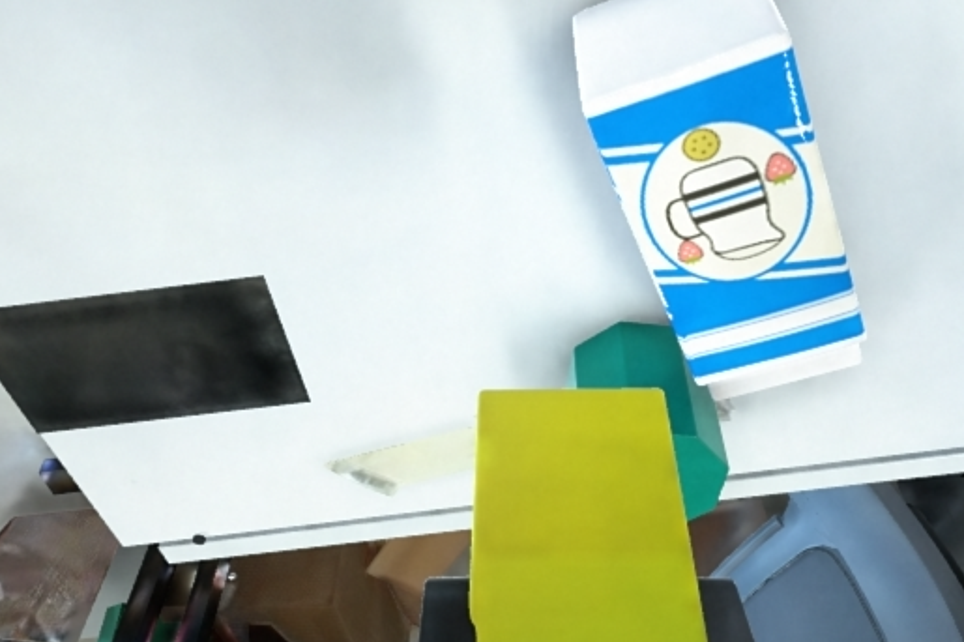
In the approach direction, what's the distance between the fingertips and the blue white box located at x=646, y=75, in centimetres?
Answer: Roughly 6.9 centimetres ahead of the tips.
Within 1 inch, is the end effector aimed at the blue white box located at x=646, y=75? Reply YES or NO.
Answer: NO
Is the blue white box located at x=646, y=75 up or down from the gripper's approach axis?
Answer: Go up.
